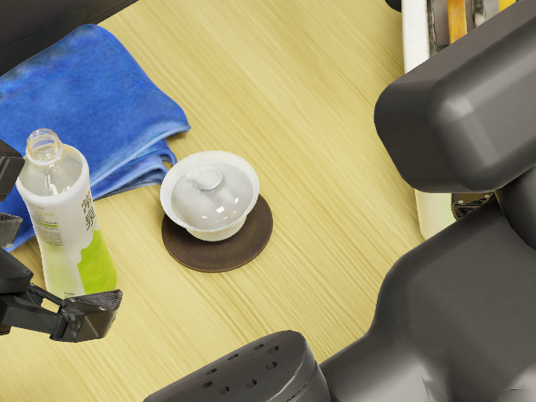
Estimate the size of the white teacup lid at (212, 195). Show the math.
Actual size ≈ 7.2 cm
Edge pixels: (171, 195), (252, 195)
Apparent size = 252 − 171 = 81 px
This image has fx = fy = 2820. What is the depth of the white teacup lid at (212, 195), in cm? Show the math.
Depth = focal length × actual size ÷ apparent size = 2820 × 7.2 ÷ 81 = 250.7 cm
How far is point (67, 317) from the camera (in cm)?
212.0
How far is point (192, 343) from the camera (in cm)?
246.2
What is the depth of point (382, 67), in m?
2.603
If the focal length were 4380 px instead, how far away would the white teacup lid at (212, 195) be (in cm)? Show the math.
Depth = focal length × actual size ÷ apparent size = 4380 × 7.2 ÷ 81 = 389.3 cm
